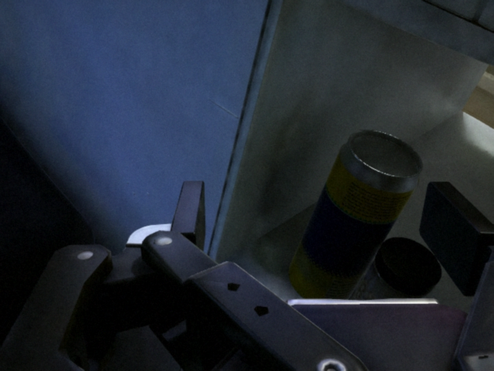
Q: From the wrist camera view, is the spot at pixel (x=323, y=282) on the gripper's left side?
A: no
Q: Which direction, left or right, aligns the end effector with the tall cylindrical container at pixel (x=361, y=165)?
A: right
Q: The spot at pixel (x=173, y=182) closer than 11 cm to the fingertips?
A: no
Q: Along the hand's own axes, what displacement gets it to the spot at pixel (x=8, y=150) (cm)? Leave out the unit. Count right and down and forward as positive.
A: -25.6, 8.2, 27.9
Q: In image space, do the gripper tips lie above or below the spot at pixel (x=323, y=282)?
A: above
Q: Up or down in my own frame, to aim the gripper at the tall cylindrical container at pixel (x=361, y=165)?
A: down
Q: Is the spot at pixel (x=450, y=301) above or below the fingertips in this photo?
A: below
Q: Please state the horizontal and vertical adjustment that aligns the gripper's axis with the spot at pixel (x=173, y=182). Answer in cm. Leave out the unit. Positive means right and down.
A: -8.3, 8.3
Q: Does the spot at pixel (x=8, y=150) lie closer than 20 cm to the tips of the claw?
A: no
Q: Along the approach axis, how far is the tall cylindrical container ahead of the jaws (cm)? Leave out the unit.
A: 11.7
